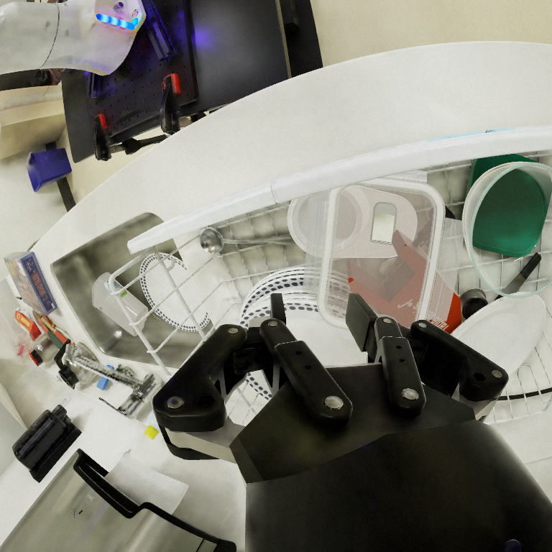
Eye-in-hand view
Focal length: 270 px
would 60 millimeters of forward travel leave the gripper short of the white wire dish rack at (227, 205)
True or false?
Answer:
true
In the gripper's camera frame: up or down to point at the white wire dish rack at (227, 205)?
Answer:
Move up in the image.
Determine whether the spot at (445, 101) or the spot at (169, 233) is closer to the gripper's fingertip.
Answer:
The spot at (169, 233) is closer.
I need to center on the white wire dish rack at (227, 205). Shift left or right?
Answer:
Left.
how far sideways is the spot at (443, 93) from the tool tip
Use millimeters.
Answer:
173 millimeters right, approximately.
If the gripper moves 50 millimeters in the direction it points, is it still short of the spot at (443, 93), or not? True or false?
Answer:
true
